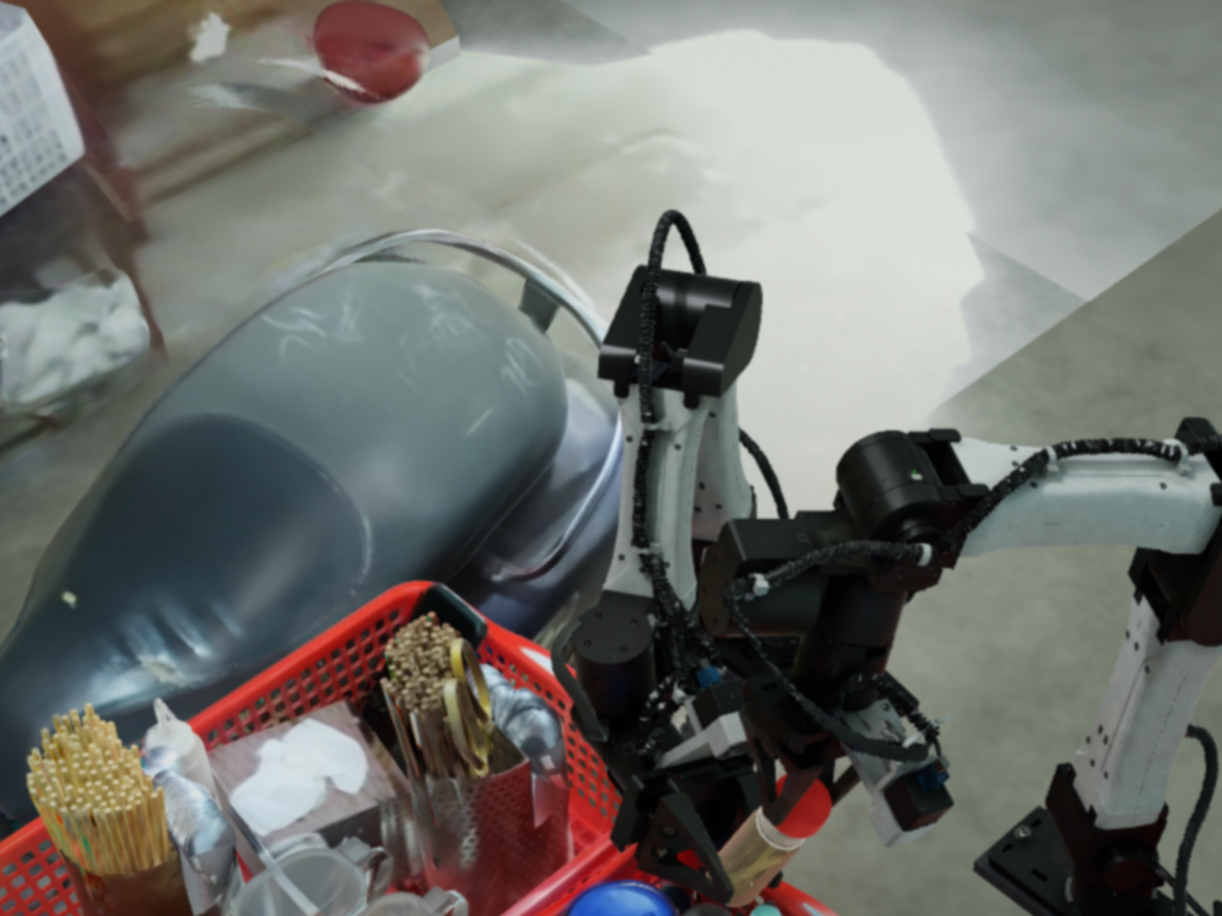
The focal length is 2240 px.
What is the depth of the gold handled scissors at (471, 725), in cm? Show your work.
Physical span ≈ 10.4 cm
Opposite edges: (457, 638), (480, 776)
Span in the image = √((480 - 457)² + (776 - 638)²) = 140 px
Distance from the camera = focal length × physical span / span in the image = 2240 × 10.4 / 140 = 166.4 cm
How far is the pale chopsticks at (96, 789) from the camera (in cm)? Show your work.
Physical span ≈ 12.7 cm
Opposite edges: (56, 714), (140, 870)
Span in the image = √((140 - 56)² + (870 - 714)²) = 177 px
Distance from the camera = focal length × physical span / span in the image = 2240 × 12.7 / 177 = 160.7 cm
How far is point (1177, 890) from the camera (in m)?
1.603
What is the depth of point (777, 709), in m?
1.410
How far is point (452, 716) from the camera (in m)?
1.585
